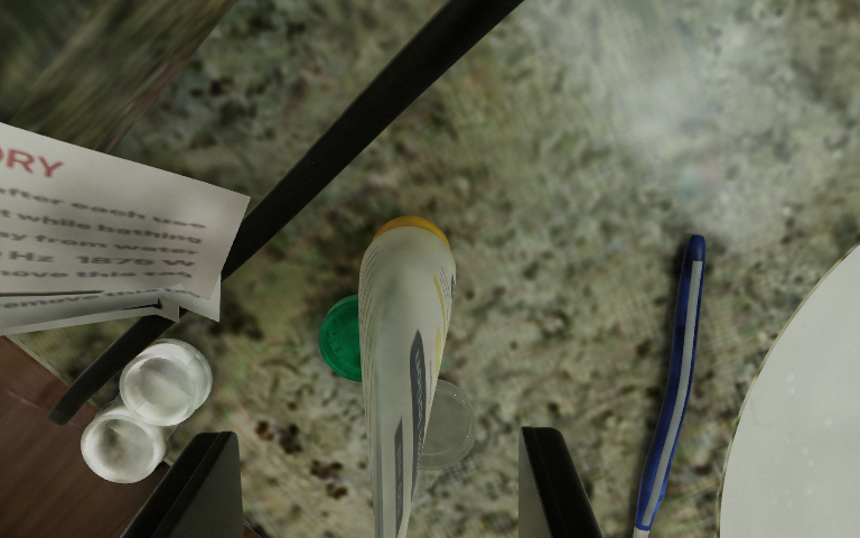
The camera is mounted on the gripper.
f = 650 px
Aligning the TCP with the surface at 120,363 requires a shift to the left.
For the fingers to line up with the white tube near 398,339, the hand should shift 0.3 centimetres to the right.
The along-axis distance from the fingertips to the surface at 99,461 works out to 14.0 centimetres.
The lateral offset of the surface at 352,137 from the gripper fingertips is 0.7 centimetres to the left.
I need to move sideways to line up with the surface at 99,461, and the move is 12.5 centimetres to the left.
Counting only the direction the gripper points, the white tube near 398,339 is ahead of the jaw tips by 0.5 centimetres.
The z-distance from the camera to the surface at 120,363 is 20.7 centimetres.
